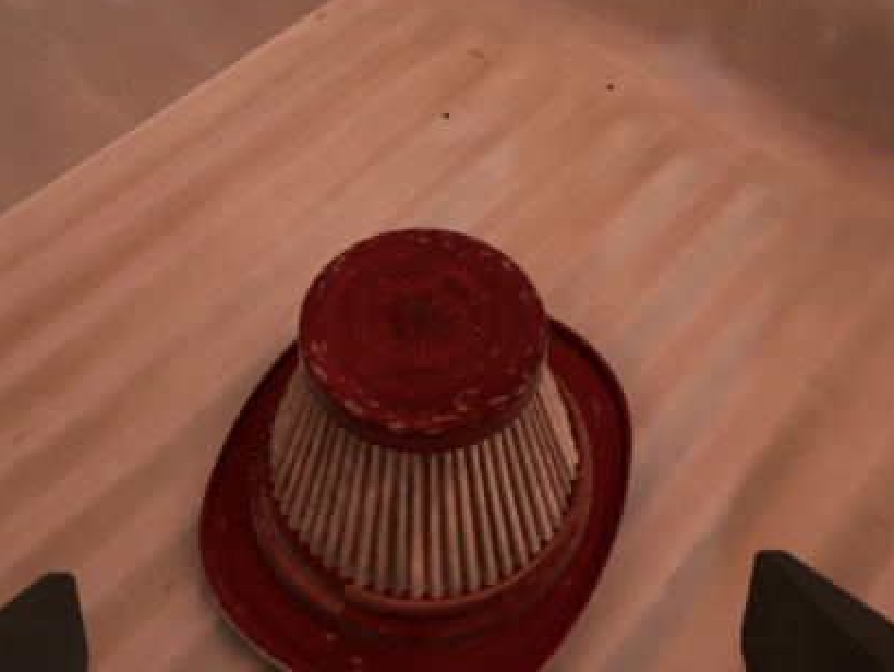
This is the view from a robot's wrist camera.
remaining TCP advance to the spot at pixel (729,535): 4 in
fingertips → the spot at pixel (225,367): 6 in
the spot at pixel (663,160) from gripper fingertips: 9 in
